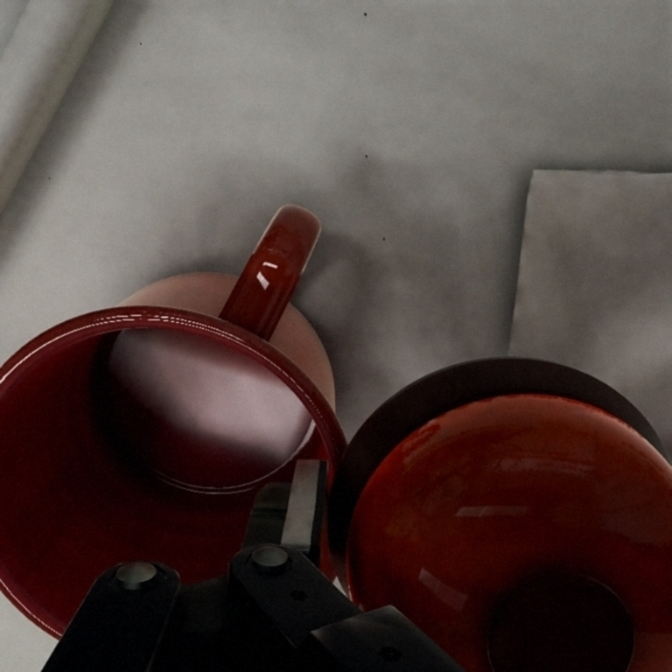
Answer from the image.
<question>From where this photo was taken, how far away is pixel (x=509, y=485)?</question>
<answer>The camera is separated from pixel (x=509, y=485) by 4.8 in.</answer>
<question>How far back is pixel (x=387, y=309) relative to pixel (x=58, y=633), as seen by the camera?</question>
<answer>How much farther pixel (x=387, y=309) is than pixel (x=58, y=633) from the camera: 2.4 in.</answer>
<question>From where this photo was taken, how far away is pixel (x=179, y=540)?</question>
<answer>The estimated depth of pixel (x=179, y=540) from the camera is 9.2 in.</answer>
